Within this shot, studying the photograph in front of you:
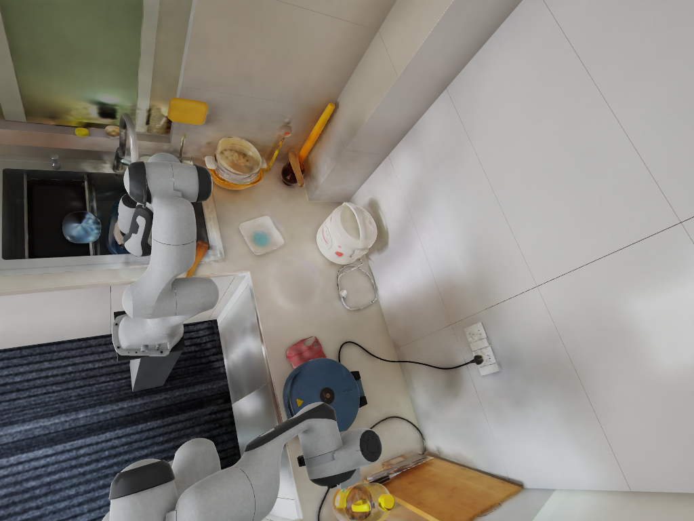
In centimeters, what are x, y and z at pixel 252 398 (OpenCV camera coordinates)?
(-42.5, 62.0, 180.5)

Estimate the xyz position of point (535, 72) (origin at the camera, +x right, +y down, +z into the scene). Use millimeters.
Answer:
(562, -560, 1202)

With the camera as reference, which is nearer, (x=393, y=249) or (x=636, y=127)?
(x=636, y=127)

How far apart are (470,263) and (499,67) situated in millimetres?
656

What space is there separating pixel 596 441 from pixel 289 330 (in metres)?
1.103

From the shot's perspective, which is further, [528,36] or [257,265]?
[257,265]

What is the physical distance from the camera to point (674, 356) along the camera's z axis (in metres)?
0.953

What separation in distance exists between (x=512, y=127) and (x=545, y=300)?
55.4 centimetres

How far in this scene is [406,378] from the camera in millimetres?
1802

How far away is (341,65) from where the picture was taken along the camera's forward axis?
155.1 centimetres

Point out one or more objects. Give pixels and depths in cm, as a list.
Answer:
- white square dish (269, 235): 180.4 cm
- shiny blue disc (85, 226): 146.3 cm
- white rice cooker (342, 228): 173.9 cm
- round cream container (229, 159): 175.7 cm
- white wall socket (489, 355): 139.8 cm

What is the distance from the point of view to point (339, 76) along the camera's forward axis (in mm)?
1599

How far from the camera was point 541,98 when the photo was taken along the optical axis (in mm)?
1189

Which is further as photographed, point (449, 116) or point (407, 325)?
point (407, 325)

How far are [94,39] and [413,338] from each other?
1.574 metres

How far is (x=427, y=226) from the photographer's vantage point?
1.628m

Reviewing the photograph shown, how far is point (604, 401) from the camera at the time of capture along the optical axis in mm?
1093

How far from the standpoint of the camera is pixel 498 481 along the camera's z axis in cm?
137.1
